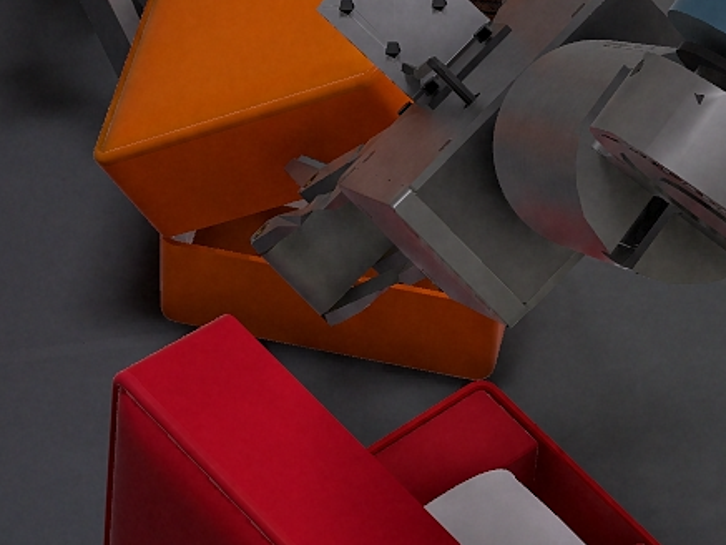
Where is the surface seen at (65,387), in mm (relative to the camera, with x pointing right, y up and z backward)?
(-89, -34, -1127)

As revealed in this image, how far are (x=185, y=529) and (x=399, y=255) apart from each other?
0.09 meters

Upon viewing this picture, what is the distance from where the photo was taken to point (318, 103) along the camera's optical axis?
1054 mm

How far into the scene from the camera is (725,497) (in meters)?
1.11

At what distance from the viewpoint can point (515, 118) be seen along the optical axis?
0.81 metres

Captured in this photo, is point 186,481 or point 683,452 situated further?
point 683,452

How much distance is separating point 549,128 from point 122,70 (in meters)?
0.40

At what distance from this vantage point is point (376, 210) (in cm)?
88.5

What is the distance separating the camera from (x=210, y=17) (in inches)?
43.46

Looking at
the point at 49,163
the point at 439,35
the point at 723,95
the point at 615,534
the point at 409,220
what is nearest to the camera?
the point at 723,95

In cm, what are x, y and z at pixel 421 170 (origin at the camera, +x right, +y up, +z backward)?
(1.3, 2.3, -85.0)

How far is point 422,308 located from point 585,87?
0.35 m

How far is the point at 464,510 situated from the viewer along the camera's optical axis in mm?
1051

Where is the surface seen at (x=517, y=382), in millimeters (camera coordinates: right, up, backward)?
(46, -33, -1135)

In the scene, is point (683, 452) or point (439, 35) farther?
point (683, 452)

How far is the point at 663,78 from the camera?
69.7 centimetres

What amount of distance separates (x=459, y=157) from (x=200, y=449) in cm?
12.9

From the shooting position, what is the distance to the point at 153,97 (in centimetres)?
109.3

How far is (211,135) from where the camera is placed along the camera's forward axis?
1074mm

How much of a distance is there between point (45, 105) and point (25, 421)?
126mm

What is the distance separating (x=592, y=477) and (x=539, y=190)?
0.34m

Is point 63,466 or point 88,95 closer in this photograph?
point 63,466

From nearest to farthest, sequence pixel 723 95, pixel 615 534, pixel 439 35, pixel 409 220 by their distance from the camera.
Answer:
pixel 723 95
pixel 409 220
pixel 439 35
pixel 615 534
